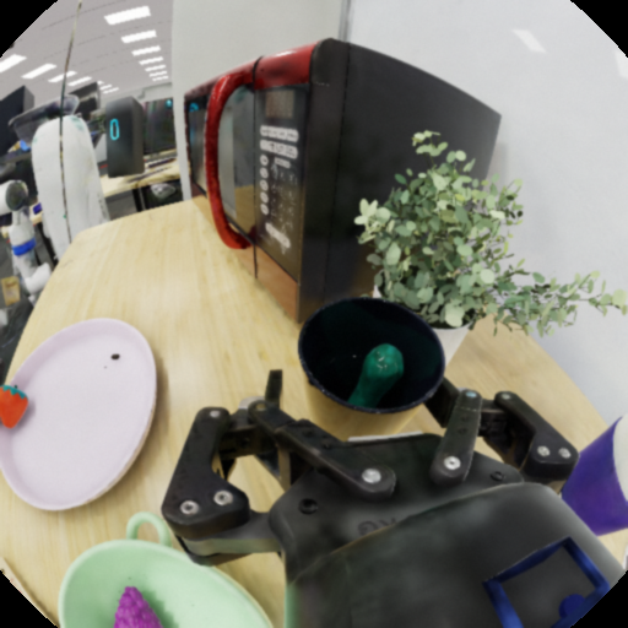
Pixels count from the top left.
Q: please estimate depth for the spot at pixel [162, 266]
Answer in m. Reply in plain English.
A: The depth of the spot at pixel [162, 266] is 0.420 m.
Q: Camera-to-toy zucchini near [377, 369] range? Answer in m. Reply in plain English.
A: The distance from the camera to the toy zucchini near [377, 369] is 0.161 m.
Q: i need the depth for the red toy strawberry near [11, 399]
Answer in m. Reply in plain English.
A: From the lens, the red toy strawberry near [11, 399] is about 0.171 m away.
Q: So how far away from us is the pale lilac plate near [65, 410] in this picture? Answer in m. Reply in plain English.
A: From where the picture was taken, the pale lilac plate near [65, 410] is about 0.211 m away.
